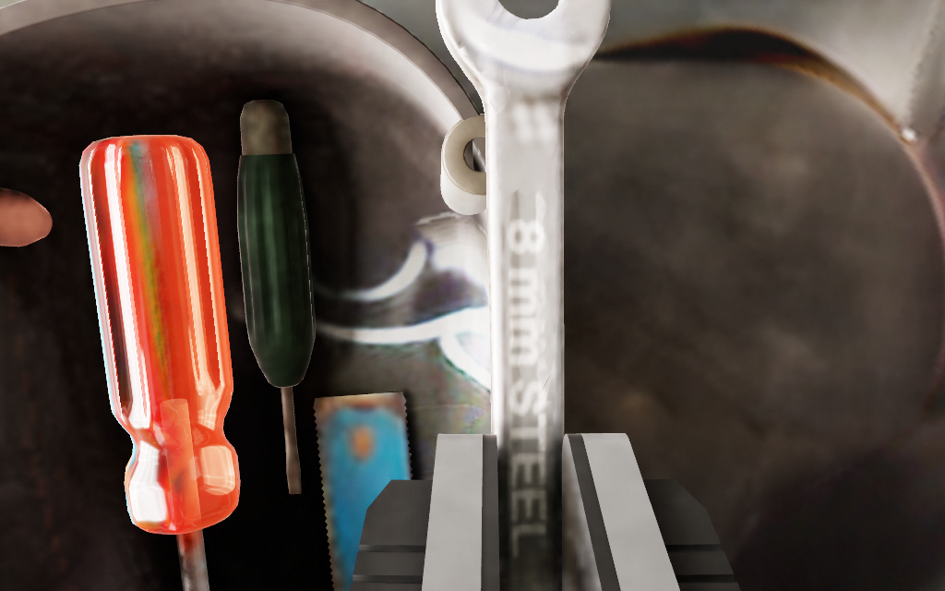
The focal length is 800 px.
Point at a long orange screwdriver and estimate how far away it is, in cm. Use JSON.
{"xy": [161, 272], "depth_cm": 17.3}
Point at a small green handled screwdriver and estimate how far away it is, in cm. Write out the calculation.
Pixel: (272, 310)
Endpoints: (261, 99), (297, 493)
Size in the image = sqrt((297 - 261)^2 + (493 - 99)^2) = 396 px
Actual size ≈ 9.7 cm
Distance from the camera = focal length * actual size / size in the image = 800 * 9.7 / 396 = 19.6 cm
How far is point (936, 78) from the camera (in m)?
0.197
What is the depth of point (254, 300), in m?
0.187
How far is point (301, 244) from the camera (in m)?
0.188
